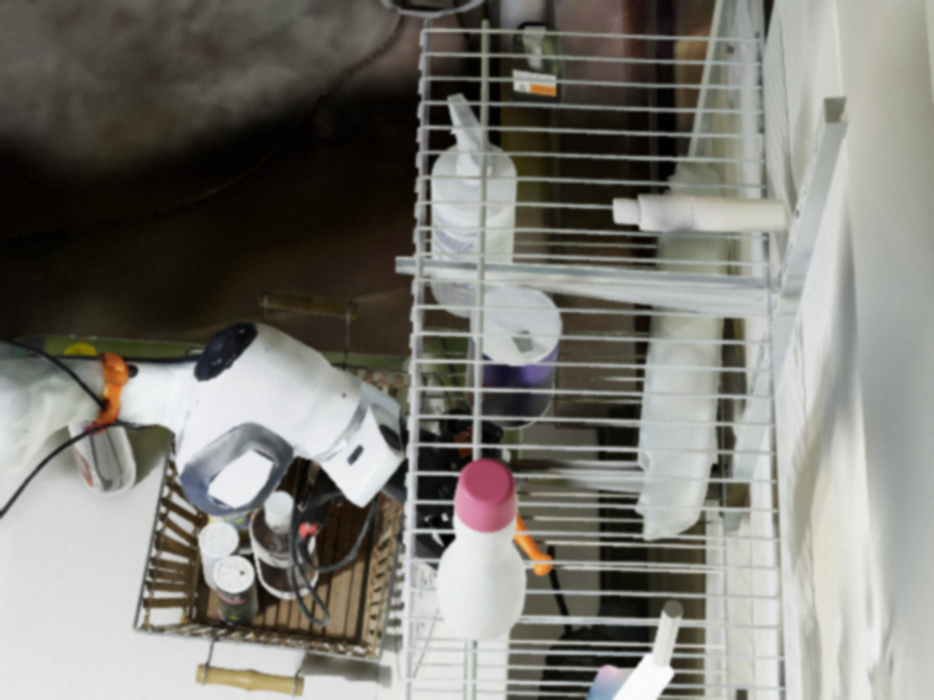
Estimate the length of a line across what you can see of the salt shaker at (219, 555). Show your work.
True size ~ 4.0 cm
Endpoints: (201, 558), (239, 552)
Apparent size = sqrt((239 - 201)**2 + (558 - 552)**2) = 38 px
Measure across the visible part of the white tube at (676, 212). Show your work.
True size ~ 14.4 cm
Endpoints: (613, 212), (784, 214)
Apparent size = sqrt((784 - 613)**2 + (214 - 212)**2) = 171 px
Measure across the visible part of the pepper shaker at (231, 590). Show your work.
True size ~ 4.2 cm
Endpoints: (216, 592), (255, 588)
Apparent size = sqrt((255 - 216)**2 + (592 - 588)**2) = 39 px
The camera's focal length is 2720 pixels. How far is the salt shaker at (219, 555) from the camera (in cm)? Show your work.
Depth = focal length * true size / apparent size = 2720 * 4.0 / 38 = 286.3 cm
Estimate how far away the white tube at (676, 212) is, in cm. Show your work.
Depth = focal length * true size / apparent size = 2720 * 14.4 / 171 = 229.1 cm
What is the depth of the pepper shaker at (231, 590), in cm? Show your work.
Depth = focal length * true size / apparent size = 2720 * 4.2 / 39 = 292.9 cm
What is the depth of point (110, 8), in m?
4.31
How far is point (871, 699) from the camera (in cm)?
187.2
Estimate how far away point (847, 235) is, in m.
2.03
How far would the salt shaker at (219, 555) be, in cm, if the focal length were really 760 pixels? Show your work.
Depth = focal length * true size / apparent size = 760 * 4.0 / 38 = 80.0 cm
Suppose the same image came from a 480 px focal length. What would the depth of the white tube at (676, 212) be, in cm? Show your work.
Depth = focal length * true size / apparent size = 480 * 14.4 / 171 = 40.4 cm
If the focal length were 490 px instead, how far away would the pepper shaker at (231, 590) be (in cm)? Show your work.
Depth = focal length * true size / apparent size = 490 * 4.2 / 39 = 52.8 cm
